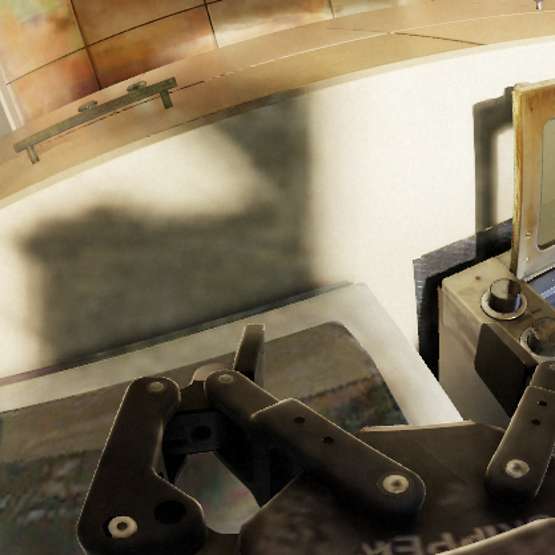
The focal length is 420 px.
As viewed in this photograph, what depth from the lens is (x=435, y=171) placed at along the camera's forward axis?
36.2 cm

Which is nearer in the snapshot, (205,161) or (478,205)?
(205,161)

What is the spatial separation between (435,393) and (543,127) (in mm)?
234

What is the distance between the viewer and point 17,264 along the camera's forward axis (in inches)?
12.58

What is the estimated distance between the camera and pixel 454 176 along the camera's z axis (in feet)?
1.21

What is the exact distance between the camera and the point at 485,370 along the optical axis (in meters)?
0.15

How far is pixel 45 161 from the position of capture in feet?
1.27

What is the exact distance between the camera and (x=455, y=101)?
0.33 m

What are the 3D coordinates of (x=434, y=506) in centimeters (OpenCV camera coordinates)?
(3.0, 4.5, 7.0)

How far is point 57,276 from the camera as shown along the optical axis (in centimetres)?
33.5

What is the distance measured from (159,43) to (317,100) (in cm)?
94.4

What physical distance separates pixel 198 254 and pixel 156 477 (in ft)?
0.95

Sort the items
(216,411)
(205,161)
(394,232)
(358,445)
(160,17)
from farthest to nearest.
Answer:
1. (160,17)
2. (394,232)
3. (205,161)
4. (216,411)
5. (358,445)

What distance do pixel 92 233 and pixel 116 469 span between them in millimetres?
283

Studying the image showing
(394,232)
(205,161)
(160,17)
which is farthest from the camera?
(160,17)

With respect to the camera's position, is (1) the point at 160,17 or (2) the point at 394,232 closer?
(2) the point at 394,232

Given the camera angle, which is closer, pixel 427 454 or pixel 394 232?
pixel 427 454

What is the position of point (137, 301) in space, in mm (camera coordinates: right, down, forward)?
(-127, 23, 368)

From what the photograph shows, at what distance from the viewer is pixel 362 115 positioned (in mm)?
318

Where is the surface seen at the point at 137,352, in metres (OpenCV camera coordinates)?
(-0.127, 0.069, 0.365)

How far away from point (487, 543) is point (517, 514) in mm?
37

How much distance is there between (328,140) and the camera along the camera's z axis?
1.063 ft

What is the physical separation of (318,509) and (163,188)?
0.29m
